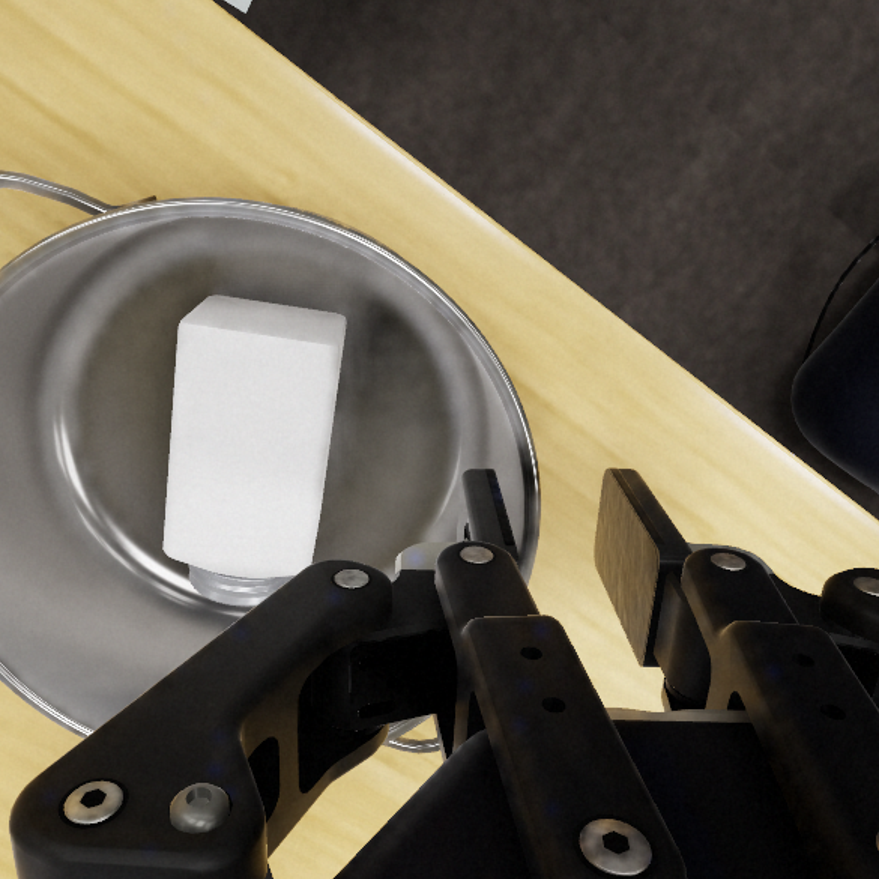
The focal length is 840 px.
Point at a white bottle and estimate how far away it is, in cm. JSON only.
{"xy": [269, 367], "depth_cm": 17.3}
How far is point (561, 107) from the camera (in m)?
0.96
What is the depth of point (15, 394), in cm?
19.3
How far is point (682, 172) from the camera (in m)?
0.99
